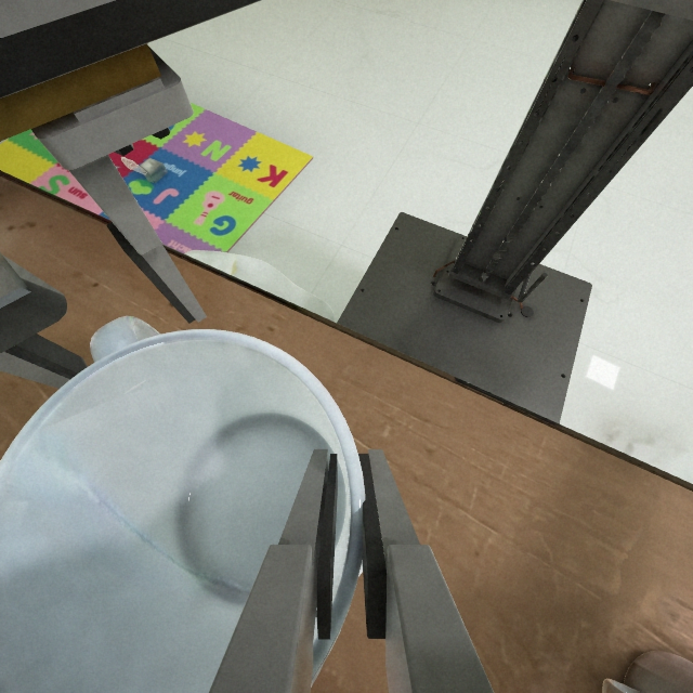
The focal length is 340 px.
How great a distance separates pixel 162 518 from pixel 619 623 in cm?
38.4

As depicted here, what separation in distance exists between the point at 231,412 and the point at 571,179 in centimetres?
61.3

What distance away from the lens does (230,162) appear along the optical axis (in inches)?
57.72

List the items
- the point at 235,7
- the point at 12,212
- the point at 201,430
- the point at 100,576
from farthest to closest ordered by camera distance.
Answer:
1. the point at 12,212
2. the point at 201,430
3. the point at 100,576
4. the point at 235,7

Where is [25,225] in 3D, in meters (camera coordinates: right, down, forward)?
(-0.423, -0.159, 0.450)

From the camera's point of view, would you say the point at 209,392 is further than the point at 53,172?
No

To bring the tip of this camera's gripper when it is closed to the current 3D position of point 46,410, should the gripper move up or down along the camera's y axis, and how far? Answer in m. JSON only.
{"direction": "up", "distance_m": 0.022}

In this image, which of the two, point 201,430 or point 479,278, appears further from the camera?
point 479,278

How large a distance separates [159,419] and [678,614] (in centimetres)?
44.6

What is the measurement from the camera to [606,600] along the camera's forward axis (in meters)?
0.300

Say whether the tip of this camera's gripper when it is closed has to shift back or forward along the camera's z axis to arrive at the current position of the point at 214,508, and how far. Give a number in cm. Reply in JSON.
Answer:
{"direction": "forward", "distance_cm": 5.4}

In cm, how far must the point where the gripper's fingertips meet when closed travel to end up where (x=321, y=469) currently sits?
1.5

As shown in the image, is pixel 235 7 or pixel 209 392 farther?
pixel 209 392

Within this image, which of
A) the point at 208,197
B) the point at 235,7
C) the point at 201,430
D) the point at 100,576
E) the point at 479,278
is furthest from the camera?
the point at 208,197

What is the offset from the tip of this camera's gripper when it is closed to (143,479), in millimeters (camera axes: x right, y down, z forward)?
(-74, 11, 25)

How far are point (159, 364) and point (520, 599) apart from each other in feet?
1.181

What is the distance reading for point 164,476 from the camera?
0.137m

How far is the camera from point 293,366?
0.277 feet

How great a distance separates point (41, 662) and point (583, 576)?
389mm

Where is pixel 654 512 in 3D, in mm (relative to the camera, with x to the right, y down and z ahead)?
(296, 159, 328)

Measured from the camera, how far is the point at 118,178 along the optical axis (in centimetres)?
7.6

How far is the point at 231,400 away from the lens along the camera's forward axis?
0.137 m

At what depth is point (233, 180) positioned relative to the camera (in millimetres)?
1427

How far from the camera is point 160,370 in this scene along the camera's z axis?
0.098 meters

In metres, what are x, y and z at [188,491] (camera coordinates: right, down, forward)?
(-0.071, 0.065, 0.154)

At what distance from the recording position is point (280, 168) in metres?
1.459

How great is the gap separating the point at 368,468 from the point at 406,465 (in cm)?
27.3
